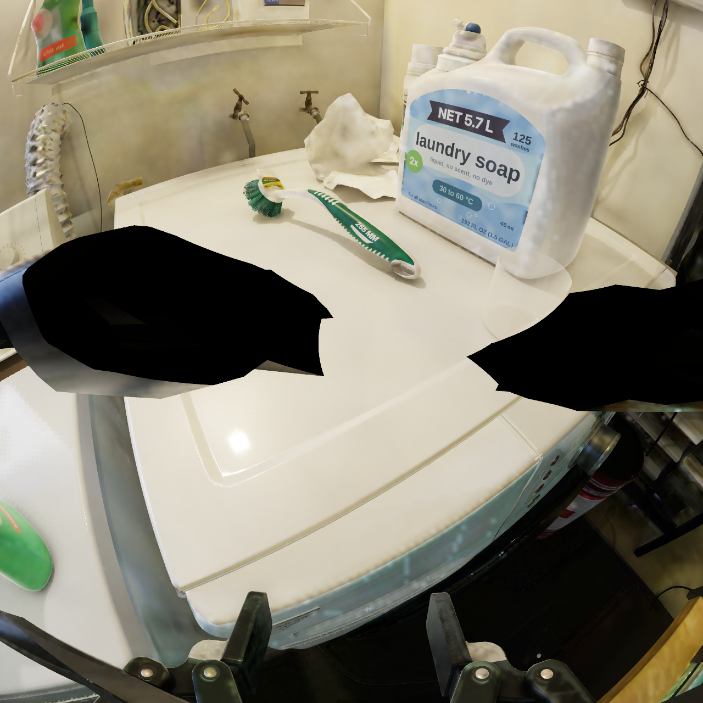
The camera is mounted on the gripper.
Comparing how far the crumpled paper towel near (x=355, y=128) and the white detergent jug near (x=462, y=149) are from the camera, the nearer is the white detergent jug.
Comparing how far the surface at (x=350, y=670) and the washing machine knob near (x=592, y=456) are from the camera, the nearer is the washing machine knob near (x=592, y=456).
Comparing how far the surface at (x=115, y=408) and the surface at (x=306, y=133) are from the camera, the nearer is the surface at (x=115, y=408).
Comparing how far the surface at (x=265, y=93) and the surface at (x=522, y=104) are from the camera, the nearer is the surface at (x=522, y=104).
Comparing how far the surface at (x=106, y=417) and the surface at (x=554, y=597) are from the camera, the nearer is the surface at (x=106, y=417).
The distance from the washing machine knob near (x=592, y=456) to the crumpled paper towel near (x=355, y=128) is 55.2 centimeters.
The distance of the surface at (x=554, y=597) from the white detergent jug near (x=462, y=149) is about 132.2 centimeters.
